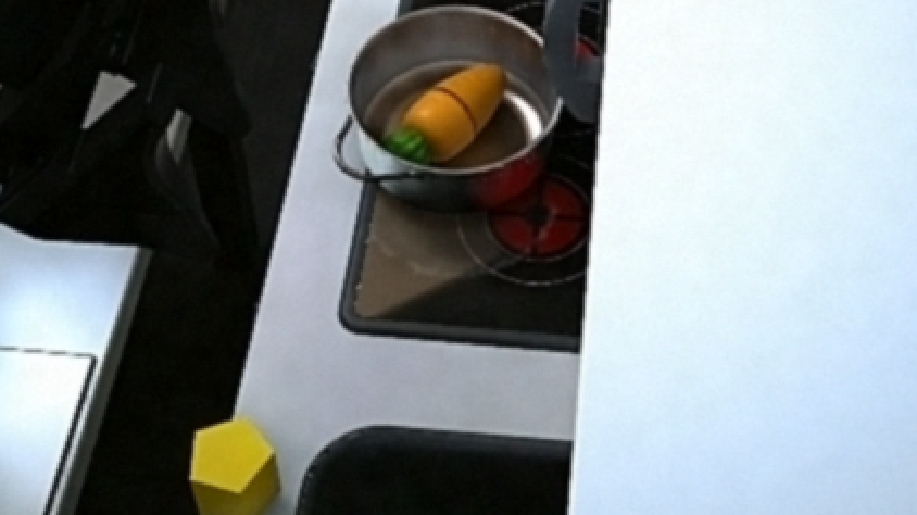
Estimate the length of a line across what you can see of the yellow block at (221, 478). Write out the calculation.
Physical size ≈ 4.1 cm
Endpoints: (191, 486), (277, 465)
Size in the image = √((277 − 191)² + (486 − 465)²) = 89 px
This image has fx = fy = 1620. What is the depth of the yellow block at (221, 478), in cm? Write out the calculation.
Distance = focal length × physical size / size in the image = 1620 × 4.1 / 89 = 74.6 cm
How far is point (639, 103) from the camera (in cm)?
46.2
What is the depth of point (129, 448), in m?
1.40
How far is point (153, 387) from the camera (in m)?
1.44
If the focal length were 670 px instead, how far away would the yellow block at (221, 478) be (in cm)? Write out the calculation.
Distance = focal length × physical size / size in the image = 670 × 4.1 / 89 = 30.9 cm
